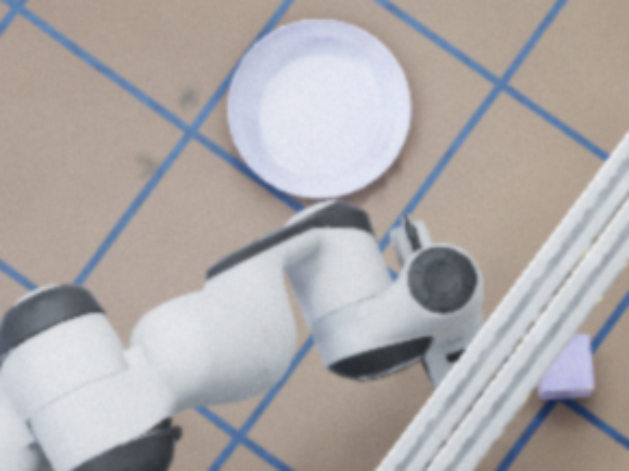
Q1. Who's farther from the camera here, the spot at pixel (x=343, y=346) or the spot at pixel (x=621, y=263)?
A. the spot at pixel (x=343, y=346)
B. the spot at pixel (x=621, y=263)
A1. A.

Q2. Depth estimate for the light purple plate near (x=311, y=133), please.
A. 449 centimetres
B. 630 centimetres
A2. A.

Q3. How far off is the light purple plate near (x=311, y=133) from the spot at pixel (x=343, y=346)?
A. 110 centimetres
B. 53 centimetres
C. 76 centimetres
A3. B.

